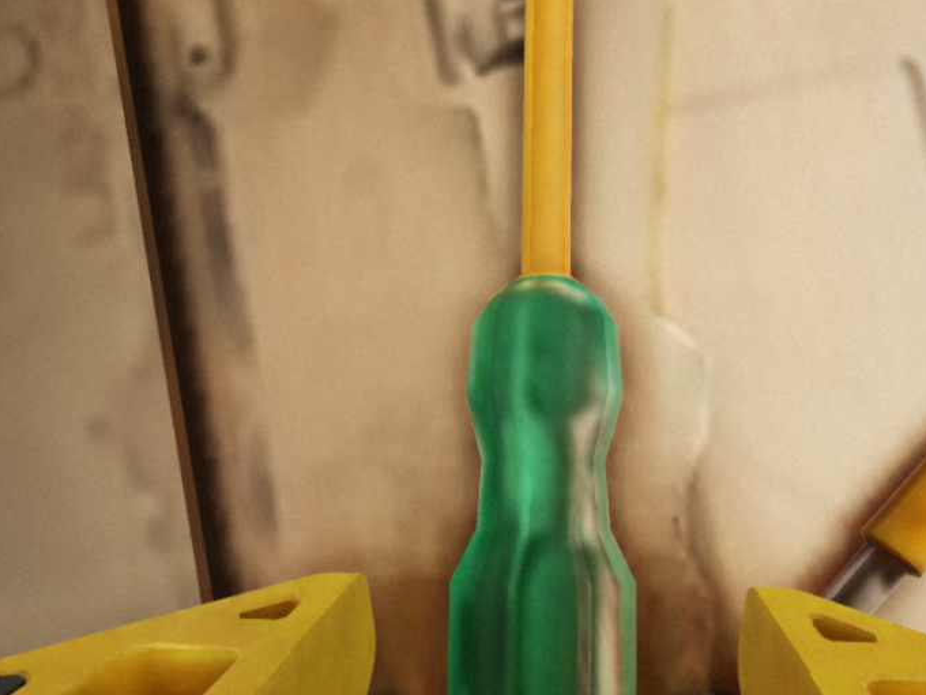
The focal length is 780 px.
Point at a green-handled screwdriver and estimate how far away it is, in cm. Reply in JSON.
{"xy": [526, 630], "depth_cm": 9.6}
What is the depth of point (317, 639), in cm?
7.8
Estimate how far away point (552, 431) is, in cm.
10.3
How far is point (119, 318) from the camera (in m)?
0.120
